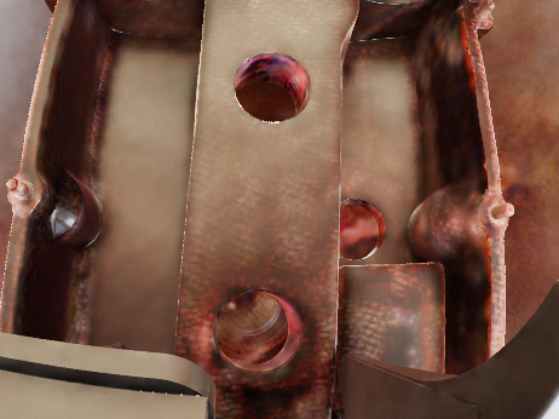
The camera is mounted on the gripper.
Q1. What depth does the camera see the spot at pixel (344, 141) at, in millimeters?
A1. 230 mm

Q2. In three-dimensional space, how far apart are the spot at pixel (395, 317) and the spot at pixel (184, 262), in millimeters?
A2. 86 mm

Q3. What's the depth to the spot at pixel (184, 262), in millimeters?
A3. 157 mm

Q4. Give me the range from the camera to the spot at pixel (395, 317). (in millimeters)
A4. 183 mm

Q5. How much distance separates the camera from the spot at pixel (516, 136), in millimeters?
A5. 257 mm

